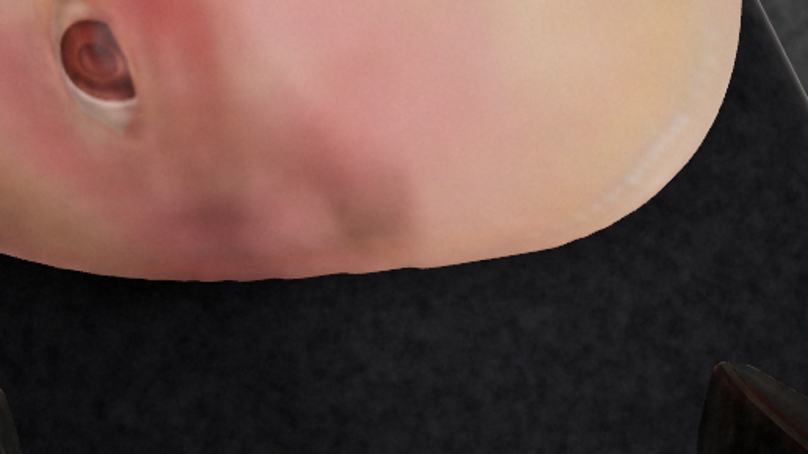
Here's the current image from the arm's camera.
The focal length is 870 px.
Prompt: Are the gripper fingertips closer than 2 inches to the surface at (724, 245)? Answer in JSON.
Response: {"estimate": false}

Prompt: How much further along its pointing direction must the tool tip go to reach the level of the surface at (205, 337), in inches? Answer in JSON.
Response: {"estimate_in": 2.8}

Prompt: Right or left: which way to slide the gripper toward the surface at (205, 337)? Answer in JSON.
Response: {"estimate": "left"}

